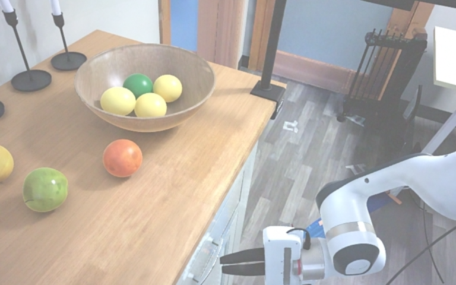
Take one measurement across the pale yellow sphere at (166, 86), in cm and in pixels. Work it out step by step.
Physical size ~ 7.2 cm
Edge pixels: (156, 79), (179, 96)
Apparent size = sqrt((179 - 156)**2 + (96 - 79)**2) = 29 px
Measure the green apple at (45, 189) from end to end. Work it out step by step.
Physical size ~ 8.4 cm
Edge pixels: (45, 167), (45, 211)
Apparent size = 211 - 167 = 44 px
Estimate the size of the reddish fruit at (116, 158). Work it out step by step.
Physical size ~ 8.0 cm
Edge pixels: (102, 158), (141, 158)
Apparent size = 141 - 102 = 39 px
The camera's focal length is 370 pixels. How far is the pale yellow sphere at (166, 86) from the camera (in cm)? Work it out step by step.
Distance from the camera = focal length * physical size / apparent size = 370 * 7.2 / 29 = 91.9 cm
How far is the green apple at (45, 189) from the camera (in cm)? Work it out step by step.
Distance from the camera = focal length * physical size / apparent size = 370 * 8.4 / 44 = 70.6 cm
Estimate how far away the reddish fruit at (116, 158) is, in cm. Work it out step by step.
Distance from the camera = focal length * physical size / apparent size = 370 * 8.0 / 39 = 75.9 cm
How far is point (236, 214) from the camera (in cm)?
105.1
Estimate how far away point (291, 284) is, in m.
0.843
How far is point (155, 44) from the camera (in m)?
1.029
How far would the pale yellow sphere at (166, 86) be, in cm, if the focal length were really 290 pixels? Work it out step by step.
Distance from the camera = focal length * physical size / apparent size = 290 * 7.2 / 29 = 72.0 cm
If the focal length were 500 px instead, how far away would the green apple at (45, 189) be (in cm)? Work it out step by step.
Distance from the camera = focal length * physical size / apparent size = 500 * 8.4 / 44 = 95.5 cm
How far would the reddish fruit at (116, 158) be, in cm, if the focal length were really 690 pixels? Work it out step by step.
Distance from the camera = focal length * physical size / apparent size = 690 * 8.0 / 39 = 141.5 cm
